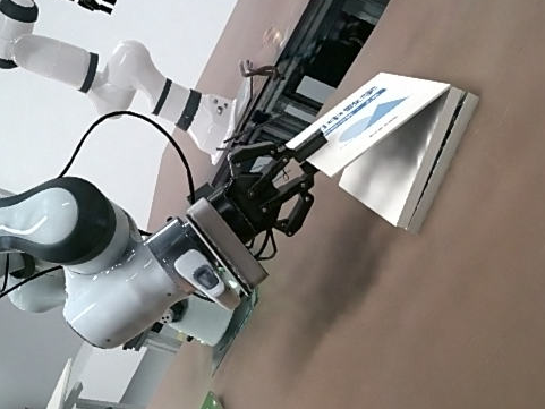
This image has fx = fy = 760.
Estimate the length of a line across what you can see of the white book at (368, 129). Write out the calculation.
True size ≈ 17.3 cm
Endpoints: (345, 190), (391, 74)
Size in the image = √((391 - 345)² + (190 - 74)²) = 125 px
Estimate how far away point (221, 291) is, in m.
0.868
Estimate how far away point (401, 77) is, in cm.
99.4
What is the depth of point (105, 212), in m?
0.854
